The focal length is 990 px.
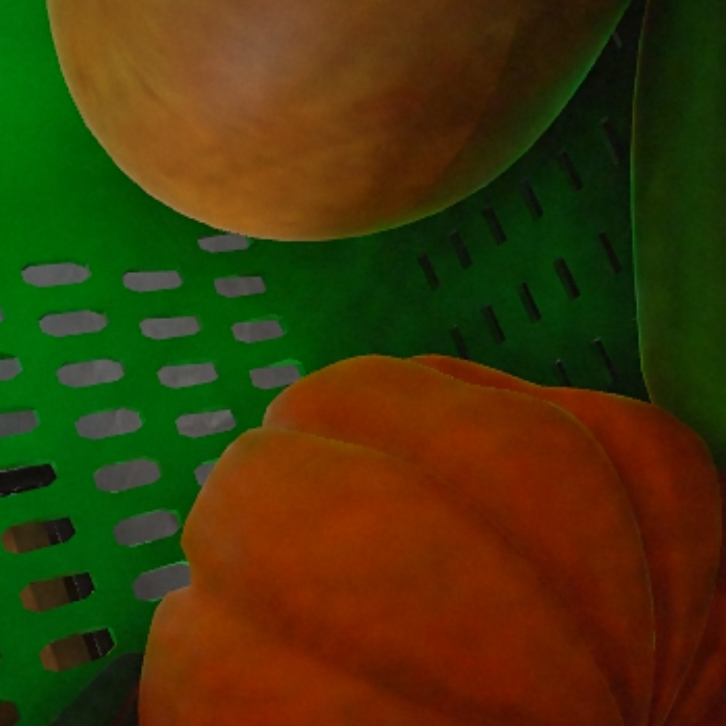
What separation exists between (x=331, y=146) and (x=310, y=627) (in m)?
0.04

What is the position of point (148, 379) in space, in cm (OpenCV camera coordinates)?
(-2.8, 0.2, 13.1)

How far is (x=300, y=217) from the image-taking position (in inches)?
3.95

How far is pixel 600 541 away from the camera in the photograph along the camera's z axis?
0.244ft

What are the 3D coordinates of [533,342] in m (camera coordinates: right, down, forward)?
(0.022, -0.003, 0.125)

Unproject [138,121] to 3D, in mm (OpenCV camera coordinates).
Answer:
(-21, -22, 93)

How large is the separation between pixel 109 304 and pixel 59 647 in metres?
0.11

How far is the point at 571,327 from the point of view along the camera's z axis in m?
0.12

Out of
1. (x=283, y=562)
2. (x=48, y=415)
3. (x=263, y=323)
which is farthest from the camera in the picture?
(x=263, y=323)

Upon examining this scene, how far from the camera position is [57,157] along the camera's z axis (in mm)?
135

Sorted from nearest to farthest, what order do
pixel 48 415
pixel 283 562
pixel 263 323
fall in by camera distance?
pixel 283 562
pixel 48 415
pixel 263 323

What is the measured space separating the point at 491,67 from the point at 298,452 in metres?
0.04

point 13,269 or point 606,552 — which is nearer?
point 606,552

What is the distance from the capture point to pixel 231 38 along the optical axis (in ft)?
0.27

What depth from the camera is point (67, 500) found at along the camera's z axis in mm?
120

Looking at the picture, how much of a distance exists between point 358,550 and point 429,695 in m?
0.01

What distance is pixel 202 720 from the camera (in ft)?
0.24

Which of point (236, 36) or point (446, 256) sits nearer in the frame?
point (236, 36)

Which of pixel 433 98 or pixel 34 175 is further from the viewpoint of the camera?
pixel 34 175

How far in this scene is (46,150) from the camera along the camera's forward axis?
0.13 metres

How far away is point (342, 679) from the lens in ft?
0.23
